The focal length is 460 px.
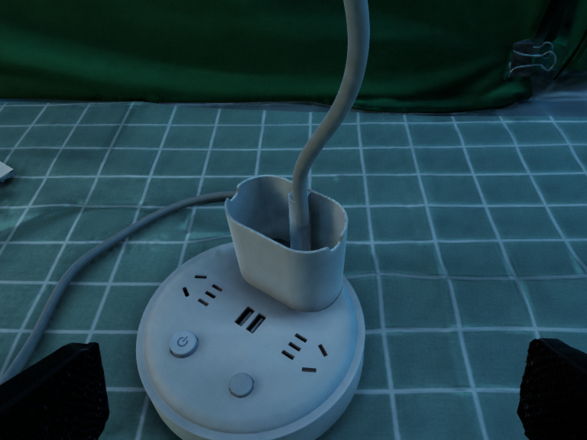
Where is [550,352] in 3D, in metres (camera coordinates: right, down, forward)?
(0.054, 0.028, 0.096)

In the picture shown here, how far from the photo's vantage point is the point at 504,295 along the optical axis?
305mm

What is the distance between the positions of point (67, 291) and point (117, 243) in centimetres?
4.9

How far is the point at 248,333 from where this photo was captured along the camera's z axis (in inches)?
10.24

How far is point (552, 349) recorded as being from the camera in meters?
0.097

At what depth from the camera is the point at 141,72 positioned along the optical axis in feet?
1.577

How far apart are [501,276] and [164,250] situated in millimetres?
244

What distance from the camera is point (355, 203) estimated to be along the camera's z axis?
0.375m

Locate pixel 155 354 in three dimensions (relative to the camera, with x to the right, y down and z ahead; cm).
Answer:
(-7.6, 7.4, 25.3)

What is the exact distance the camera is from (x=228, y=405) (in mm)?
232

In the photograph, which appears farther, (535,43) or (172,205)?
(535,43)

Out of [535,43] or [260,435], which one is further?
[535,43]

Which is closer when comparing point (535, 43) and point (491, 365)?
point (491, 365)

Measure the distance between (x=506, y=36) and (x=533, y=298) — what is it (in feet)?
0.887

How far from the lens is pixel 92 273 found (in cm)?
33.4

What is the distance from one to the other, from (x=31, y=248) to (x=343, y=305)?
247mm

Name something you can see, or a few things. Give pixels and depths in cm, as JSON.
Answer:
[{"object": "power cord", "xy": [102, 247], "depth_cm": 34.1}, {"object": "white table lamp", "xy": [288, 312], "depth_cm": 26.9}, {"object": "binder clip", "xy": [524, 53], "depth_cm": 41.4}]

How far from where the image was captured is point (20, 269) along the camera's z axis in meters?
0.339
